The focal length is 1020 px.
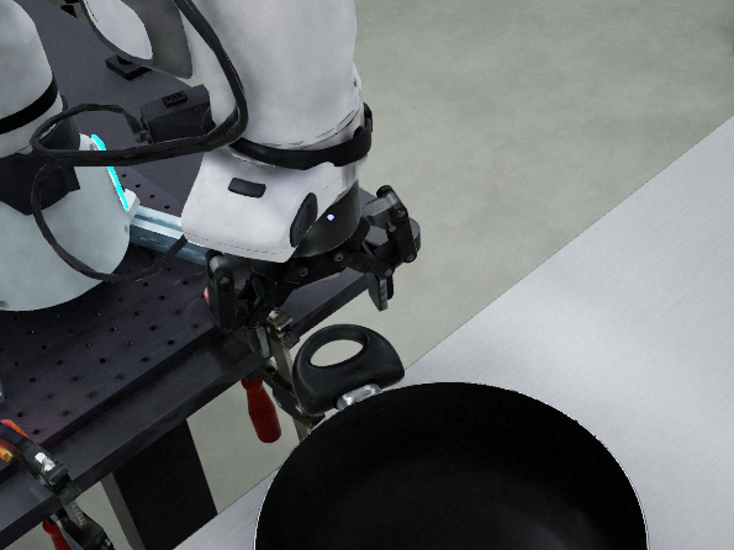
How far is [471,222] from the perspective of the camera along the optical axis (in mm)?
2421

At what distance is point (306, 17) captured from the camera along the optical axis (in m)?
0.500

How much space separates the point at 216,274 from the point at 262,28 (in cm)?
19.7

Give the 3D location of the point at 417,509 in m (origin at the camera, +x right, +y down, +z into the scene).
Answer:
(0.038, 0.176, 0.760)

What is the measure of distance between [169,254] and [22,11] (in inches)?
10.05

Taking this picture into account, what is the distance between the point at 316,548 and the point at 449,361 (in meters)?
0.212

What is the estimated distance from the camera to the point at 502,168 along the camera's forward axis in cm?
256.7

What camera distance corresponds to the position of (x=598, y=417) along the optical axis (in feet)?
2.665

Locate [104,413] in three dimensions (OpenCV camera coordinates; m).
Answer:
(-0.208, 0.110, 0.808)

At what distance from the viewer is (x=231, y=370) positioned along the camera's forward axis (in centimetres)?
83.2

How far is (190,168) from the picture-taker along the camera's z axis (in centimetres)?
104.1

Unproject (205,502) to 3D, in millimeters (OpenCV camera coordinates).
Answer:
(-160, 226, 1009)

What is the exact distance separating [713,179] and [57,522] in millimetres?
696

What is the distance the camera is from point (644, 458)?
2.558 feet

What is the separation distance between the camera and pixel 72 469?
770 millimetres

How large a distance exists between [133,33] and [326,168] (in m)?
0.126

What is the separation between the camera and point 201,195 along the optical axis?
1.853 feet
